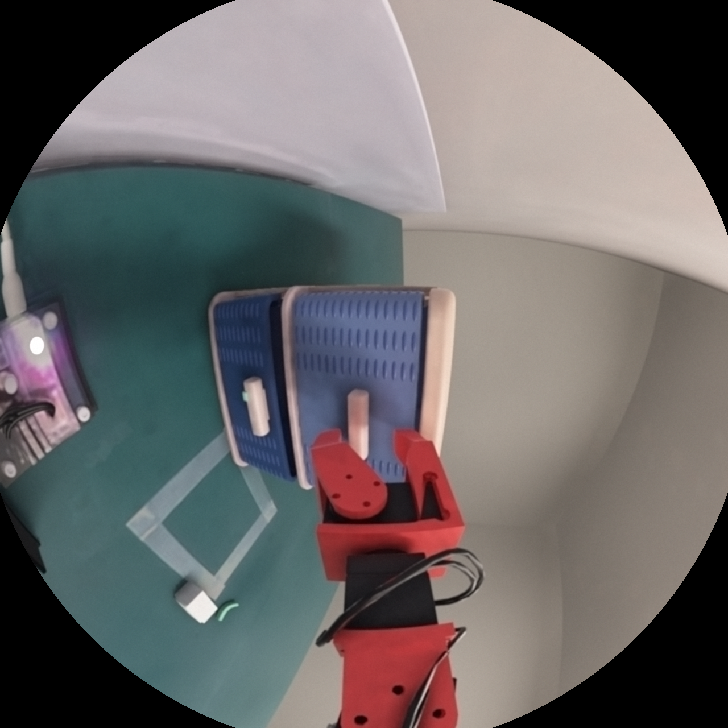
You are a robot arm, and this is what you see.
<question>Before grasping the spot at pixel (275, 538), should you move the gripper right? Answer in JSON.</question>
<answer>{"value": false}</answer>
<question>what's the forward distance to the spot at pixel (311, 599) from the fingertips along the gripper's pointing direction
[inches] Roughly is fine. Answer in JSON.</question>
<answer>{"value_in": 3}</answer>
<question>Is the spot at pixel (343, 242) less than 25 inches from where the fingers end? Answer in JSON.</question>
<answer>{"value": true}</answer>
<question>What left/right and up/down correction puts the spot at pixel (311, 599) dead ahead of the jaws in inches? Roughly is fine. Answer in JSON. Count right and up as positive.</question>
<answer>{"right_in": -4, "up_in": -16}</answer>
<question>From where this photo was taken, how far away is the spot at pixel (275, 538) in inches? Roughly is fine. Answer in JSON.</question>
<answer>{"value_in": 9}</answer>
